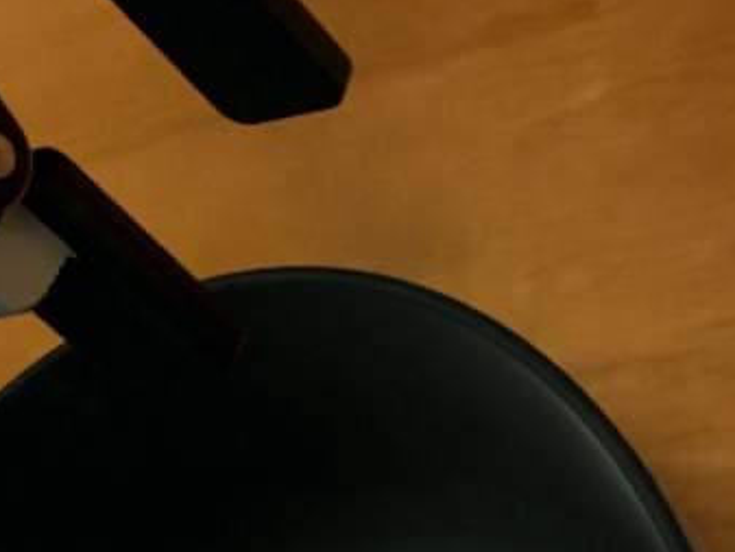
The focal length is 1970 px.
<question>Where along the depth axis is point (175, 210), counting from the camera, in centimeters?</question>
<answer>38.0 cm.</answer>
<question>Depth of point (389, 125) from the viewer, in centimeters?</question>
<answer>35.2 cm.</answer>
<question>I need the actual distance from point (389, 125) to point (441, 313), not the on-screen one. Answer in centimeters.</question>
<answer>11.3 cm.</answer>
